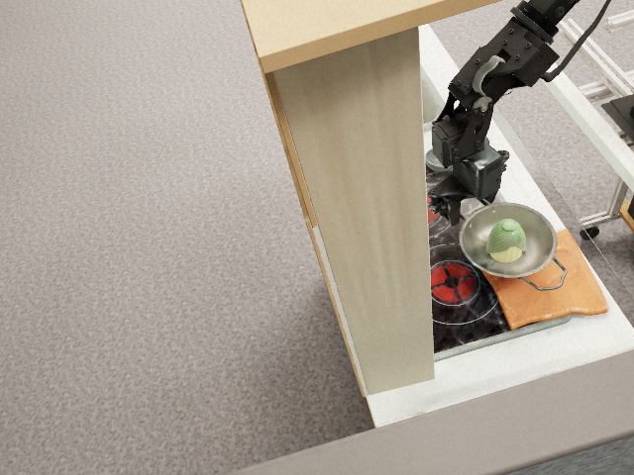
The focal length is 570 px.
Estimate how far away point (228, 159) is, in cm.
178.9
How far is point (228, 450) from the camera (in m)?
1.238
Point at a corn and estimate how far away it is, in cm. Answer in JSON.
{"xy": [500, 237], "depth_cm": 59.4}
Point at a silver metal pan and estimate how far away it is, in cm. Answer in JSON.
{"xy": [538, 241], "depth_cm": 62.1}
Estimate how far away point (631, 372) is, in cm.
32.8
